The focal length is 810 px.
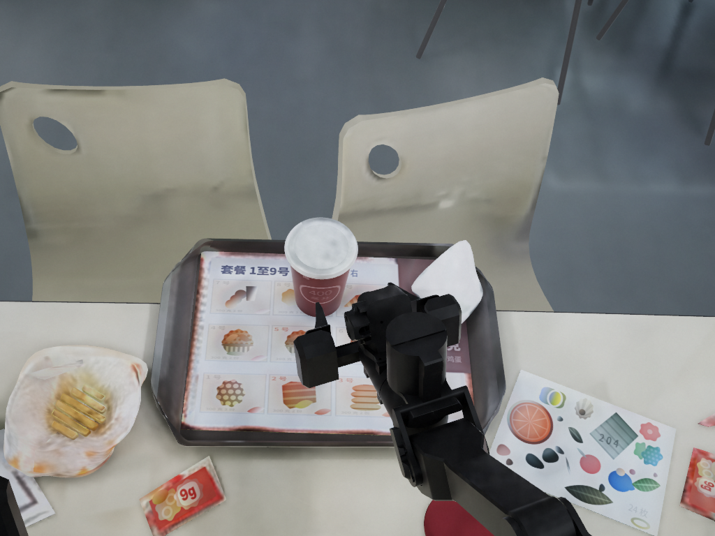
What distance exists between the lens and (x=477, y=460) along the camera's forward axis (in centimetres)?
69.4

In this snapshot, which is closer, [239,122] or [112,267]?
[239,122]

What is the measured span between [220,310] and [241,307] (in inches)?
1.13

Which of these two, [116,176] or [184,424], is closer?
[184,424]

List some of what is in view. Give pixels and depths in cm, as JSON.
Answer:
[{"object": "illustrated white sheet", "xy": [564, 449], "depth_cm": 100.7}, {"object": "dark tray", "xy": [184, 271], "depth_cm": 109.8}, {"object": "small red packet", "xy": [195, 489], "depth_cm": 94.0}]

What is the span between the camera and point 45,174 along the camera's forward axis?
121.8 centimetres

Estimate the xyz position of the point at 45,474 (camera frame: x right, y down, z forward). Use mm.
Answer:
(-363, 240, 942)

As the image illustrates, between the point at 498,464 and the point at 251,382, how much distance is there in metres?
0.428

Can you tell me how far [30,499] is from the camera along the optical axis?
0.928 meters

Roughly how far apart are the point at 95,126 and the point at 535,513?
34.14 inches

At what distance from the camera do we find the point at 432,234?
4.545ft

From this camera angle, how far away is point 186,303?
1.075 m

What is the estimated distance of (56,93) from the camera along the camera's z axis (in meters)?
1.125

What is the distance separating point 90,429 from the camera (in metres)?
0.951

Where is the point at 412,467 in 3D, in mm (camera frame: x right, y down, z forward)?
(50, 183, 742)

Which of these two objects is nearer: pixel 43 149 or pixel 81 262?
pixel 43 149

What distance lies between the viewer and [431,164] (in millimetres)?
1235

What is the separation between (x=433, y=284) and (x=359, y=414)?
20.3 centimetres
